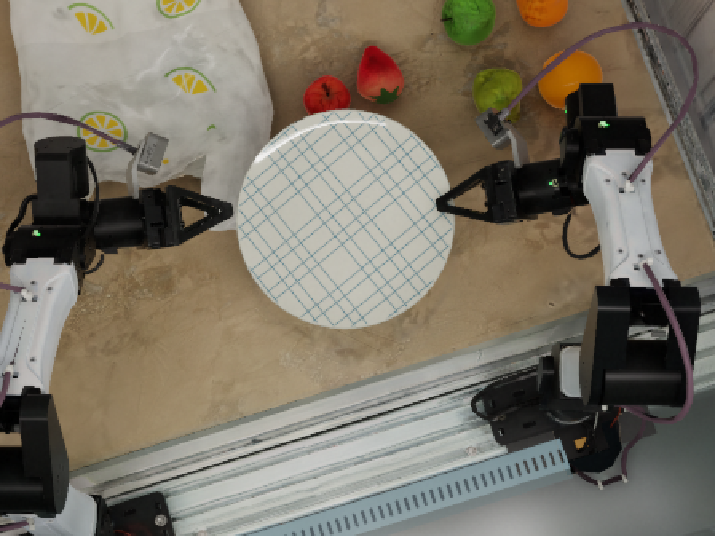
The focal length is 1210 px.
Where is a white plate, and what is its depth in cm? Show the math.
Position in the image: (356, 225)
Opposite edges: (236, 219), (454, 219)
Size in pixels = 454 - 236 = 218 px
Real size ≈ 25.2 cm
Distance from the camera = focal length · real size / size in pixels = 1210 · 25.2 / 218 = 139.9 cm
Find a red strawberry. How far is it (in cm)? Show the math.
Position in the image: (371, 75)
Opposite edges: (380, 49), (380, 103)
Size in pixels = 103 - 49 = 54 px
Real size ≈ 7.1 cm
Distance from the camera = focal length · real size / size in pixels = 1210 · 7.1 / 54 = 159.1 cm
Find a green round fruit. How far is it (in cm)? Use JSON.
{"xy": [462, 24], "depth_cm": 154.7}
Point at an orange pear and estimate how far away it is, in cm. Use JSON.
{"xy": [548, 0], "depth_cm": 152.8}
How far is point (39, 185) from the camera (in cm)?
128.8
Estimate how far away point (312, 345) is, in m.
1.528
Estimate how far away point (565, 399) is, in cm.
135.4
